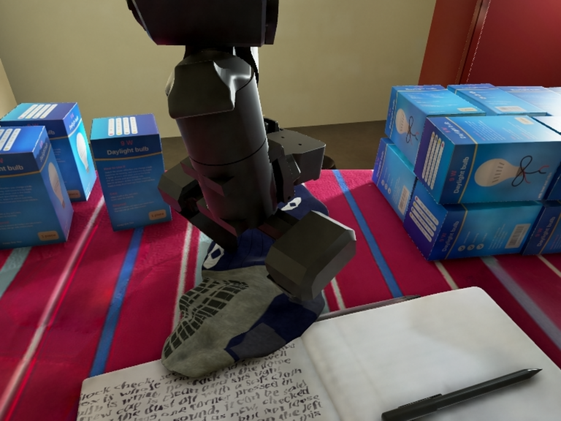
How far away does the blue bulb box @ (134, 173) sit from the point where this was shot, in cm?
41.1
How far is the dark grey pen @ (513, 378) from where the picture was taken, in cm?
28.0
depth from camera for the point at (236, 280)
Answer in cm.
36.4
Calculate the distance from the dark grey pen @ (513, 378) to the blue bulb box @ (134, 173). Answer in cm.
39.6
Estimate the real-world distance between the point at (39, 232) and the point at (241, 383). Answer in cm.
28.6
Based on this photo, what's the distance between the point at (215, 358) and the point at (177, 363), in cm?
2.8
